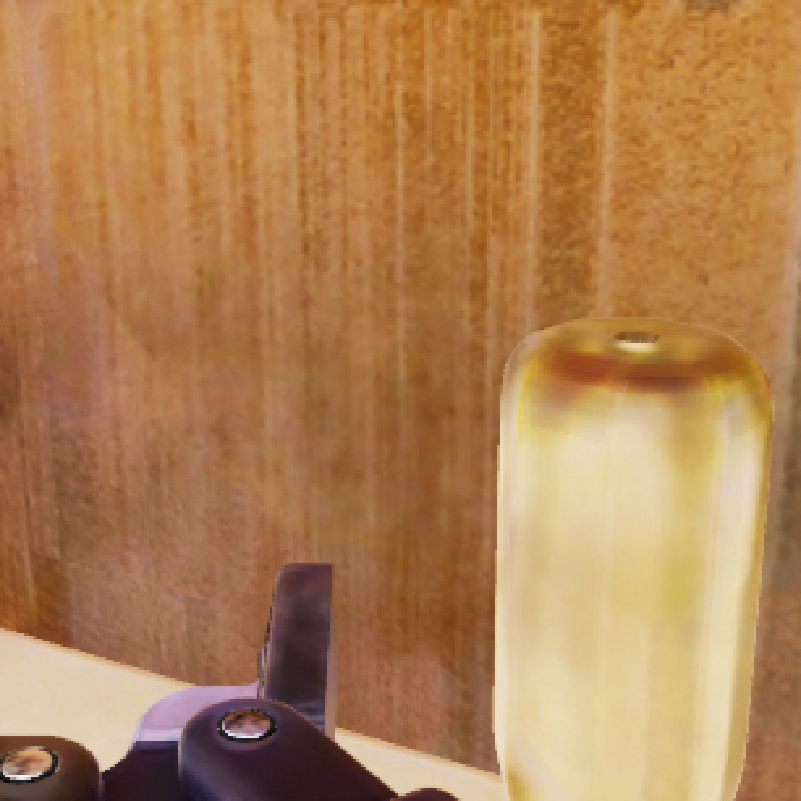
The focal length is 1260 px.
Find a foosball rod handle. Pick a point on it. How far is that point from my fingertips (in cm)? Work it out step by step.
Where the fingertips would meet: pixel (619, 594), depth: about 17.3 cm
Foosball rod handle: pixel (653, 425), depth: about 15.0 cm
Forward = object depth - fingertip depth = 15.0 - 17.3 = -2.3 cm
Right of the fingertips: about 0.1 cm
Down from the fingertips: about -2.4 cm
Distance = sqrt(forward^2 + right^2 + down^2) = sqrt((-2.3)^2 + 0.1^2 + (-2.4)^2) = 3.3 cm
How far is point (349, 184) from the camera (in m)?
1.11
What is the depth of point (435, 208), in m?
1.08
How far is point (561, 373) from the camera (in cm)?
15.4
